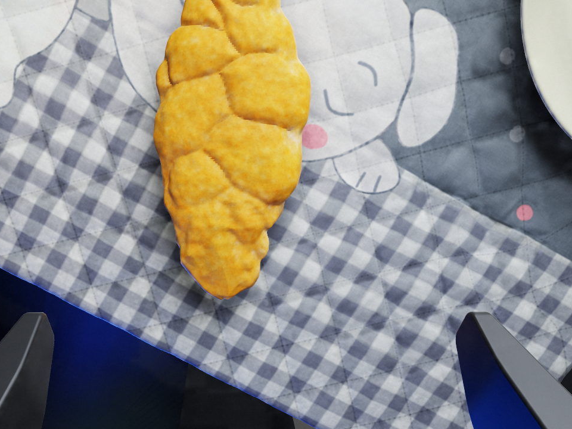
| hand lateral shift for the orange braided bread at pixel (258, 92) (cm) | 1.2 right |
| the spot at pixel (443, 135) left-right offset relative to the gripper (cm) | 12.1 right |
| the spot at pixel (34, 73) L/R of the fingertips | left |
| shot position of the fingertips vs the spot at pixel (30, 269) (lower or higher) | lower |
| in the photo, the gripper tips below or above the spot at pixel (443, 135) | below |
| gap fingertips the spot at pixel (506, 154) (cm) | 26.4 |
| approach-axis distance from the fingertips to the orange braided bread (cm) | 17.4 |
